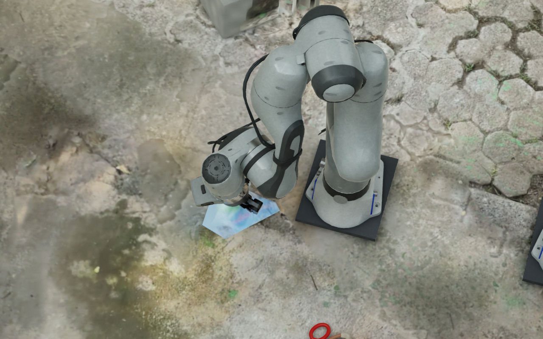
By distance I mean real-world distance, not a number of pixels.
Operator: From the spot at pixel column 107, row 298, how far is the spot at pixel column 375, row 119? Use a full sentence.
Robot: The vector from the spot at pixel column 107, row 298 to the spot at pixel column 375, row 119 has a length of 0.80 meters.
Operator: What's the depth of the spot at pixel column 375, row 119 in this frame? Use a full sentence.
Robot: The camera's distance to the spot at pixel column 375, row 119 comes out to 4.00 meters.
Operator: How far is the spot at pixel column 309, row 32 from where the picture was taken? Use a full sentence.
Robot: The estimated depth of the spot at pixel column 309, row 32 from the camera is 3.82 meters.
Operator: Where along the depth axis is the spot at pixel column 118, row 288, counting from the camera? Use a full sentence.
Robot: From the lens, the spot at pixel column 118, row 288 is about 4.31 meters away.
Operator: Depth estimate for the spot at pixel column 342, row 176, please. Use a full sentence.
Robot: The camera is separated from the spot at pixel column 342, row 176 by 4.07 meters.
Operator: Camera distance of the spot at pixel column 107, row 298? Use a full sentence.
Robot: From the viewpoint of this photo, the spot at pixel column 107, row 298 is 4.30 meters away.
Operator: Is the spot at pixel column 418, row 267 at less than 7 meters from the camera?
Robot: yes
